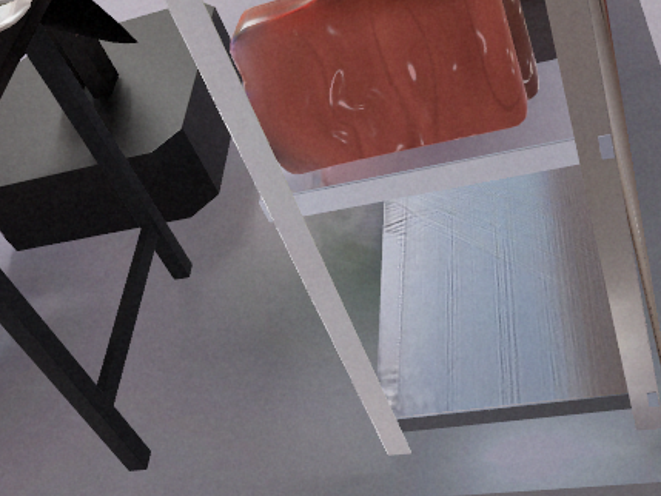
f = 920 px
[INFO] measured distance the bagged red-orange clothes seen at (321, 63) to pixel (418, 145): 0.17 m
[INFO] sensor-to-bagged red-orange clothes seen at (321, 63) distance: 1.03 m
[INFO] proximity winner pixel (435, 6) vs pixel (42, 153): Pixel (435, 6)
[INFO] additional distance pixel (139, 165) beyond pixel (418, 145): 0.86 m
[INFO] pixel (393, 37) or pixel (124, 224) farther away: Pixel (124, 224)
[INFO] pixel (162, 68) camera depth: 2.19 m
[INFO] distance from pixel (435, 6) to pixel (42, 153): 1.38 m
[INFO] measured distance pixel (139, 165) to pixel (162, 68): 0.32 m
